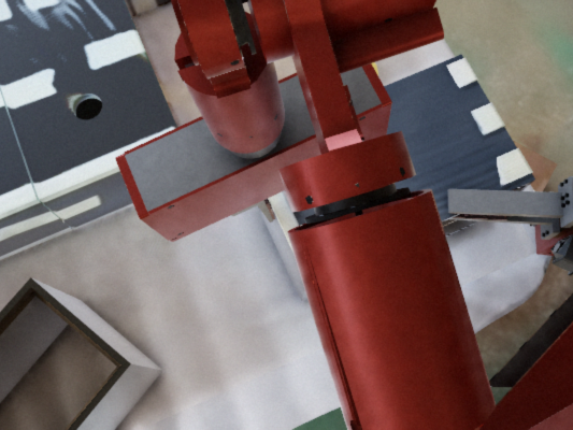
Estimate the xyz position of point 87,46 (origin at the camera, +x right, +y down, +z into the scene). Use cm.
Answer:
(-18.5, -15.7, 61.2)

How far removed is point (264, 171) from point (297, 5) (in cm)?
17.3

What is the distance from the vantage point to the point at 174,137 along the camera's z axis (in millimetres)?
394

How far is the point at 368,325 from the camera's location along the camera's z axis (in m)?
0.24

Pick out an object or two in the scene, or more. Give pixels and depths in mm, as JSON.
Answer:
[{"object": "dark open box", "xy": [44, 319], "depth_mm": 581}]

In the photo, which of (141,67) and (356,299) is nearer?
(356,299)

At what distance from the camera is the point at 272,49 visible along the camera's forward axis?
254mm

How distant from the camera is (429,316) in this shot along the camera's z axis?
0.24 m

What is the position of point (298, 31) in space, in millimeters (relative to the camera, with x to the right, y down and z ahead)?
(4, -67, 243)

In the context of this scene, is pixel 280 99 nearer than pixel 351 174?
No

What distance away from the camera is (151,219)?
39.4 centimetres

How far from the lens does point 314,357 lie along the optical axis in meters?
0.64

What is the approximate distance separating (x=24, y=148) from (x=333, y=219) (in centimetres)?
39.8

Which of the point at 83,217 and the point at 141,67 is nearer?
the point at 141,67

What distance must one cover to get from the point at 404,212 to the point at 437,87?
0.39 metres

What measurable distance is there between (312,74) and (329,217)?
2.10 inches

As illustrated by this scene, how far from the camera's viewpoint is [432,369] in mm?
240

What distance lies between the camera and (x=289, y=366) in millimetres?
639
